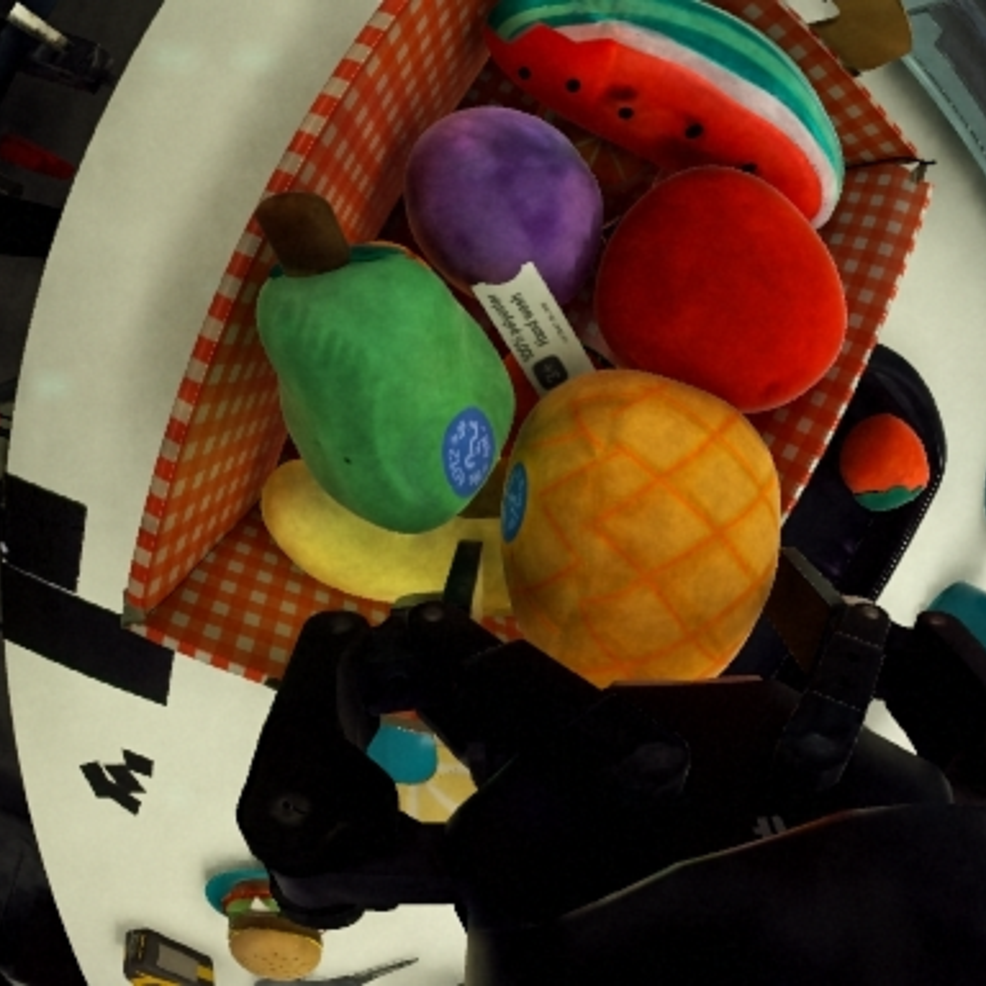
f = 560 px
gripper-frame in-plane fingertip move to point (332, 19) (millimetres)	left: 112 and up: 207
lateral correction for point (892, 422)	right
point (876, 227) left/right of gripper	right
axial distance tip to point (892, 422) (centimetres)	10.6
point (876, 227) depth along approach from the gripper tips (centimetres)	3.0
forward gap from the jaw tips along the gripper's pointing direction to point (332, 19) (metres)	0.063
